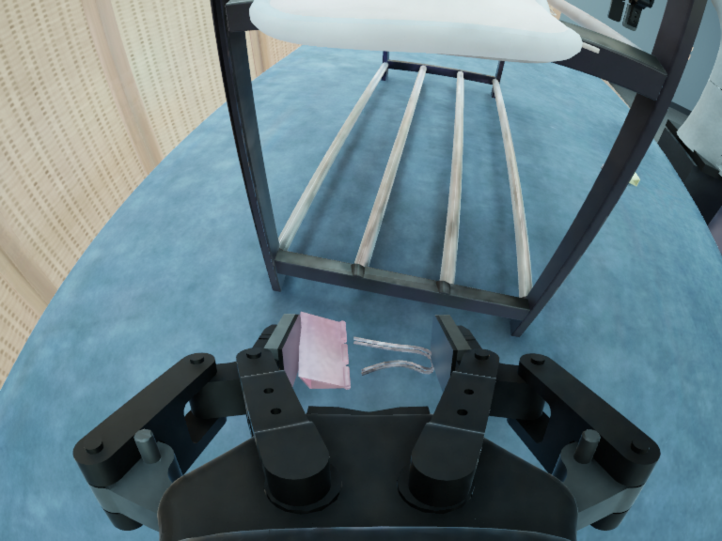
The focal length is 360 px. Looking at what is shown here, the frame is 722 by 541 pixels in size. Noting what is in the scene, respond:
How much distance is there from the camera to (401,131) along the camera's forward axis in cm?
33.9

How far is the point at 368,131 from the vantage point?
1.321ft

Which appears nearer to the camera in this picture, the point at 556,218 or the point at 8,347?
the point at 556,218

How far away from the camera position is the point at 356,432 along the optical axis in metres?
0.075

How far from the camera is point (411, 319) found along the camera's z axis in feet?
0.802

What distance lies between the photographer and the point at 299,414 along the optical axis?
0.238 ft

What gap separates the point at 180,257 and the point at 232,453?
0.253m

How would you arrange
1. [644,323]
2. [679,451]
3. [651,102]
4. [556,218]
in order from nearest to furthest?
[651,102] < [679,451] < [644,323] < [556,218]

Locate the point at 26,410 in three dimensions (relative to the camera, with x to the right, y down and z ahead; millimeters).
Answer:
(-271, 114, 181)

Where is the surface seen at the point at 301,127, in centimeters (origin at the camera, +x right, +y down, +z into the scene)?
(-7.3, -17.6, 41.0)

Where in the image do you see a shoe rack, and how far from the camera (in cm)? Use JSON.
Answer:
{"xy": [624, 55], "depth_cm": 8.5}

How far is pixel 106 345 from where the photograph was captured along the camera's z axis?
0.738ft

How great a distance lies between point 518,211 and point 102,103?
0.735 m

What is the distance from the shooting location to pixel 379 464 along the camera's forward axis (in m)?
0.065

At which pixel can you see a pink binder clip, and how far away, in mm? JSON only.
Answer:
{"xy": [323, 369], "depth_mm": 147}

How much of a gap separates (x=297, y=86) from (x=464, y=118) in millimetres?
258

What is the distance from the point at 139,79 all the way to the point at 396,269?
719 millimetres

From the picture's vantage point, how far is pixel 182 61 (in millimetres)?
663

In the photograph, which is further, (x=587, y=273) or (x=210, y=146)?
(x=210, y=146)
